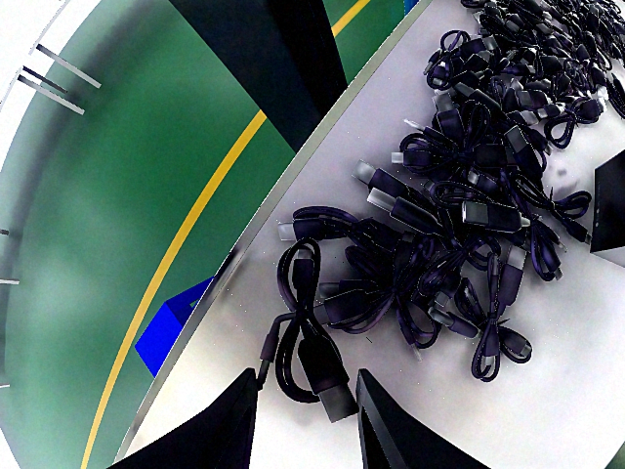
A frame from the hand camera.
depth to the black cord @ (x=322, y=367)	4.0 inches
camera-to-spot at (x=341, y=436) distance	6.3 inches
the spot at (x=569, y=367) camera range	4.9 inches
